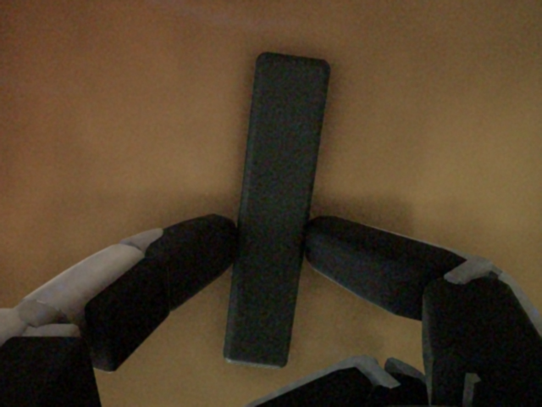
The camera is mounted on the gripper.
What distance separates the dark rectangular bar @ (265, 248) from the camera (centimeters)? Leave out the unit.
12.1
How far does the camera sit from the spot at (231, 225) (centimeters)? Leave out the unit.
12.0
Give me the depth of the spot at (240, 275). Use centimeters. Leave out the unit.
12.3
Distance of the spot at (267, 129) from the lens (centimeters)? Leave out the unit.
11.5
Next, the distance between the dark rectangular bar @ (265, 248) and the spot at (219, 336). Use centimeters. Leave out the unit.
5.0
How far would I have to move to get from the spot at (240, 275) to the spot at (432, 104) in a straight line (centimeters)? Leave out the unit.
7.7
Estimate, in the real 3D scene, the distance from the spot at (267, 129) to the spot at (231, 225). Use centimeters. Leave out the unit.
2.8
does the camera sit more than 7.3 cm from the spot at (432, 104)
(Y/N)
Y
